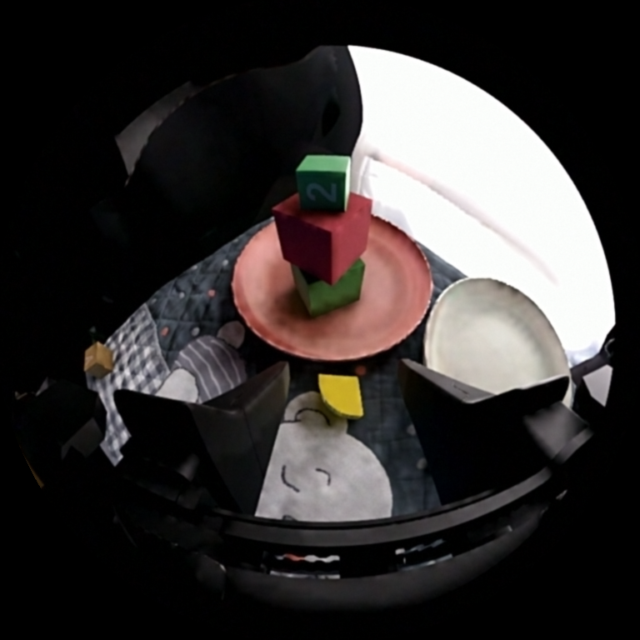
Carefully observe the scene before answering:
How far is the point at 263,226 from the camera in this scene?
0.29 m

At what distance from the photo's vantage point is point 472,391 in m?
0.06

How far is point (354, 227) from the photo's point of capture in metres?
0.14

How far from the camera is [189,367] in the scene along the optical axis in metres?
0.19

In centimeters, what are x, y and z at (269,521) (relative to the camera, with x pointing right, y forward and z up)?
(-1.1, 3.4, -4.3)

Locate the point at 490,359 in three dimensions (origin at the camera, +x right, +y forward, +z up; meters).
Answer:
(0.167, 0.174, -0.039)

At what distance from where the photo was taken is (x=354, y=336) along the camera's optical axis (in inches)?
7.66

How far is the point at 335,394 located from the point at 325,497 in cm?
8.6

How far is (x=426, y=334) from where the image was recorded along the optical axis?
0.17 metres

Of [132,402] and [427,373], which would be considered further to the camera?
[427,373]

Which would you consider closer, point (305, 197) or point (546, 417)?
point (546, 417)

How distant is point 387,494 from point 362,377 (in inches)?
4.04

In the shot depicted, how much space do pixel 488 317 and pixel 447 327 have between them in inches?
2.41

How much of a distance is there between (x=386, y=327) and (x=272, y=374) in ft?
0.44

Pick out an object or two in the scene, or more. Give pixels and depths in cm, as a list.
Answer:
- green cube [322,303]: 19.1 cm
- yellow quarter round block [332,394]: 14.9 cm
- red cube [342,239]: 13.4 cm
- small green block [334,171]: 10.5 cm
- brown block [98,362]: 16.7 cm

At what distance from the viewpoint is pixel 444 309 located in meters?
0.19

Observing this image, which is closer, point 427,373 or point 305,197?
point 427,373

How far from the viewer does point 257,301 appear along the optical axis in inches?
8.41
